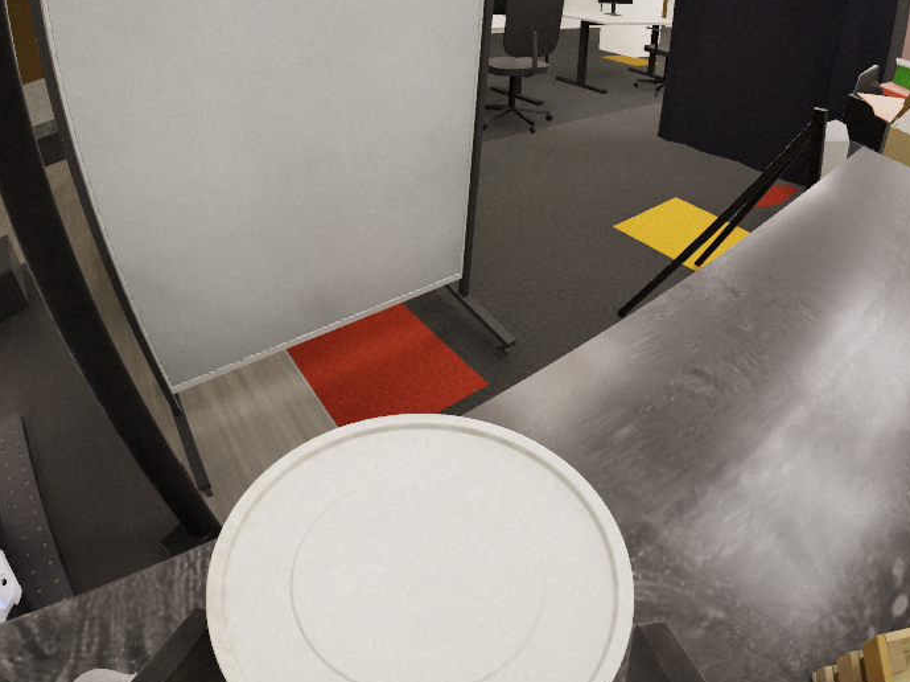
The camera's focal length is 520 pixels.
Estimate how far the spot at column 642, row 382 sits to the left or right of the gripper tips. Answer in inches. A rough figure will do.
Right by 5 inches.
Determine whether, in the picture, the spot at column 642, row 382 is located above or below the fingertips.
Above.
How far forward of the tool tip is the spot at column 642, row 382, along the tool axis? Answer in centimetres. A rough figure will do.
26 centimetres.
